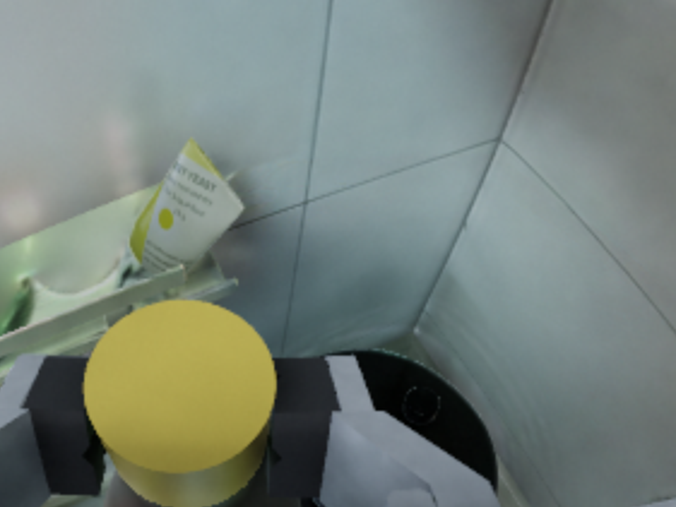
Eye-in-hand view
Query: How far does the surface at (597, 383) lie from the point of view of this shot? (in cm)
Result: Roughly 54.2cm
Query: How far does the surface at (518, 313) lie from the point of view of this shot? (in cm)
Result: Roughly 62.4cm
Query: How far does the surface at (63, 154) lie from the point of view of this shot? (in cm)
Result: Roughly 29.8cm
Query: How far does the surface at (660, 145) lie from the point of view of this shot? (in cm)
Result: Roughly 40.8cm
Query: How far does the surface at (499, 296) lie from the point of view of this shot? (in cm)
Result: Roughly 64.5cm
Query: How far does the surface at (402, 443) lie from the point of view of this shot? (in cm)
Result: Roughly 7.3cm
